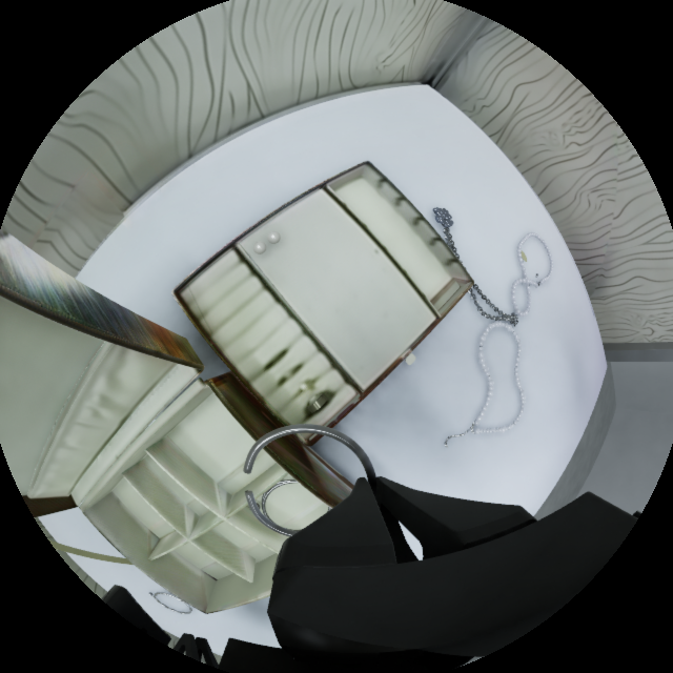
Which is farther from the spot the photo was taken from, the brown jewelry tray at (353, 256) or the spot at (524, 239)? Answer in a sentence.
The spot at (524, 239) is further away.
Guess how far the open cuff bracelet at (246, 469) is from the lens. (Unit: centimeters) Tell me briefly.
9.1 centimetres from the camera.
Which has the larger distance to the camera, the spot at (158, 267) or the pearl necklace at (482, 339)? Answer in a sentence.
The pearl necklace at (482, 339) sits farther back.
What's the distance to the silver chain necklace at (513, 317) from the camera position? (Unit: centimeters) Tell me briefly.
Around 24.1 centimetres.
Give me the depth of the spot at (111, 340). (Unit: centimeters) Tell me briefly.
Looks like 6.1 centimetres.
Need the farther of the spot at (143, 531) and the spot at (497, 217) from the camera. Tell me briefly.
The spot at (497, 217).
